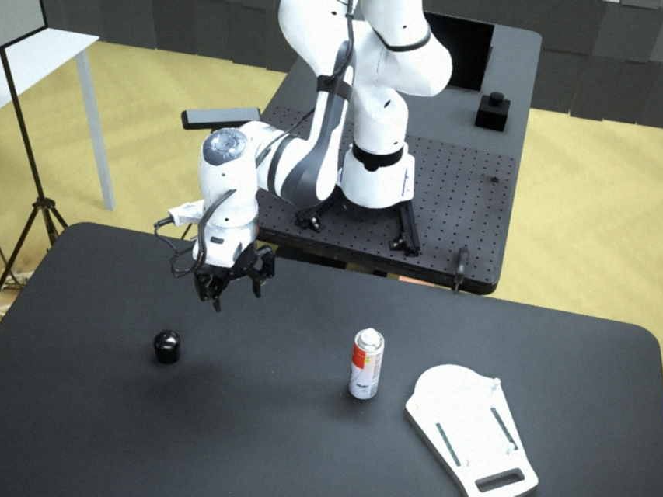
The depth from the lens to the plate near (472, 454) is 1.32 metres.
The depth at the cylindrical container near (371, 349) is 1.32 metres.
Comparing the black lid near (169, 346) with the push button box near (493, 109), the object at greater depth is the push button box.
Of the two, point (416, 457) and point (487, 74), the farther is point (487, 74).
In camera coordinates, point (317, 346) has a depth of 1.50 metres.
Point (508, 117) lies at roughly 2.11 metres from the camera.
